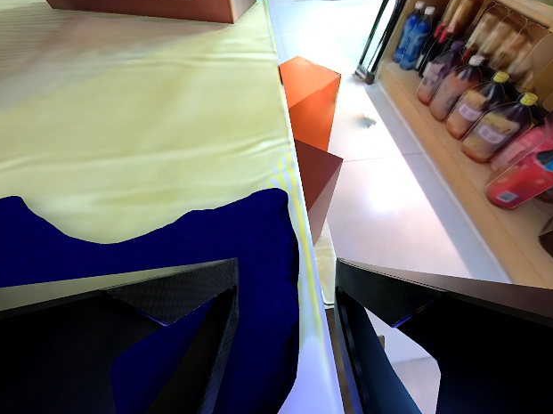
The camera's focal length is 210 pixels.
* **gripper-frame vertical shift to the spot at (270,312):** down 25 mm
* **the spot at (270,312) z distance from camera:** 98 mm
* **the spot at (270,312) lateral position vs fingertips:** left 7 mm
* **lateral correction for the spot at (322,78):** right
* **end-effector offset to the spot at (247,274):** left 20 mm, down 12 mm, forward 21 mm
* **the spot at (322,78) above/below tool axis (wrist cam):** up 196 mm
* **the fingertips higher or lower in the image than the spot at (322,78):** lower
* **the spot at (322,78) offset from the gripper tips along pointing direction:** 338 mm
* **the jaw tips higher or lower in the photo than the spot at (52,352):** higher
